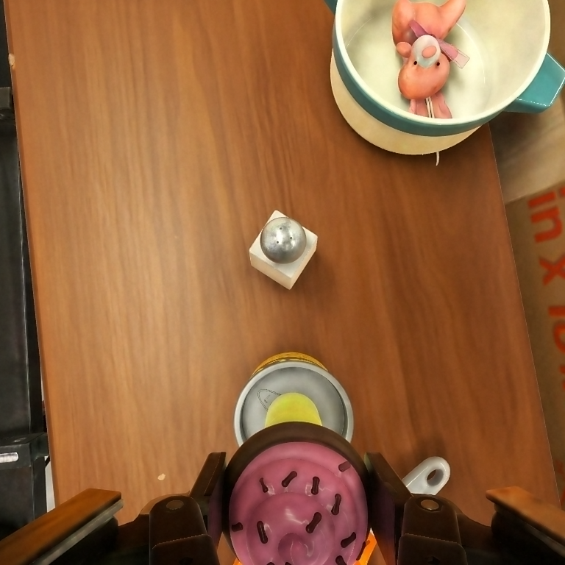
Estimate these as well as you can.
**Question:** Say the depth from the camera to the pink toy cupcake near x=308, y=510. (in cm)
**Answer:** 10.7

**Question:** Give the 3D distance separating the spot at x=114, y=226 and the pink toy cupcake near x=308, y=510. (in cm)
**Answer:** 23.9

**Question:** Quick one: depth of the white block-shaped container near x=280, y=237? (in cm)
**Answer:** 19.7

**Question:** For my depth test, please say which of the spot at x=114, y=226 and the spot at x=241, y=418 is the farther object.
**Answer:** spot at x=114, y=226

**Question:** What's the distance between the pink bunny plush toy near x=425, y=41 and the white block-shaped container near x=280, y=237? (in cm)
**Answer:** 16.6

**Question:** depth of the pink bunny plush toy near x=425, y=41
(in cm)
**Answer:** 24.4

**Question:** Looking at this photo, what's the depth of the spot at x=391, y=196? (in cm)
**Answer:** 28.0

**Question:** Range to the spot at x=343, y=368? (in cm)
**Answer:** 27.2

